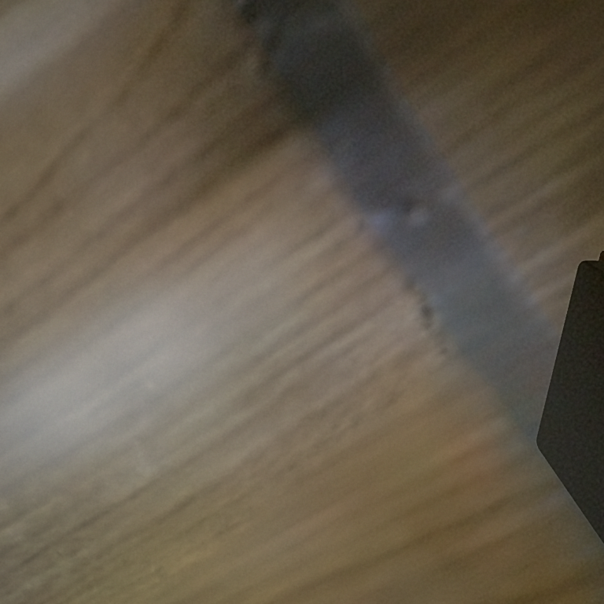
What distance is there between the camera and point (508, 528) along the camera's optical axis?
139 millimetres

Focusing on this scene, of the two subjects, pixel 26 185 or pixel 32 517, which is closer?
pixel 26 185

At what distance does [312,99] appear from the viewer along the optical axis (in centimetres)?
11.3

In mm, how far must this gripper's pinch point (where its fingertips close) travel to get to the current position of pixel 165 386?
70

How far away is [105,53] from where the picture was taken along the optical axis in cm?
11.1

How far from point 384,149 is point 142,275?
0.190ft

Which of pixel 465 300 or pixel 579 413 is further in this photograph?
pixel 465 300

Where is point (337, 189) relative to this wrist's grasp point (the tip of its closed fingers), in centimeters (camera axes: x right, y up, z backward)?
(1.3, 3.0, -5.2)

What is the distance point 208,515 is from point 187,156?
8.5 centimetres

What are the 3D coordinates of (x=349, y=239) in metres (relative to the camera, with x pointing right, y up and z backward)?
(0.010, 0.013, -0.121)

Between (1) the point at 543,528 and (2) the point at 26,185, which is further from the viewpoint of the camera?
(1) the point at 543,528

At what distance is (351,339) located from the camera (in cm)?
12.6

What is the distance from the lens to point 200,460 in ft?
0.441

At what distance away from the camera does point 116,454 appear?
0.134 metres

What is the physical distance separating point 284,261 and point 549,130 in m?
0.060

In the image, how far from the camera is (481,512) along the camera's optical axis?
138 mm

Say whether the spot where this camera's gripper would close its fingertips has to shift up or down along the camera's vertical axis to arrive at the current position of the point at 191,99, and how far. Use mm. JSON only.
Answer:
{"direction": "up", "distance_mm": 47}

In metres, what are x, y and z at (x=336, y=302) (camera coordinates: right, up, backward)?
(0.008, 0.000, -0.124)

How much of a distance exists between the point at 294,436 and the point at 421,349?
36mm

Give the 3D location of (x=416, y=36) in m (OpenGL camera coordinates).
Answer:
(0.022, 0.052, -0.110)

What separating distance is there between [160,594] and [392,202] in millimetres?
113

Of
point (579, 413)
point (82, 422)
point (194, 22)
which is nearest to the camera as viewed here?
point (579, 413)

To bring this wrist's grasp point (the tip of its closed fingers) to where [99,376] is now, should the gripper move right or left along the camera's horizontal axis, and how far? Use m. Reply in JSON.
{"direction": "left", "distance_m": 0.041}

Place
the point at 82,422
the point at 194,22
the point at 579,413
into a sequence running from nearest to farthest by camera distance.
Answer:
the point at 579,413, the point at 194,22, the point at 82,422

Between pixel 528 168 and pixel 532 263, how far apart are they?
0.020 m

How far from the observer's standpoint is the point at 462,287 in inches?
4.85

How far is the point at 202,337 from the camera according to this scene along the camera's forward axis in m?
0.126
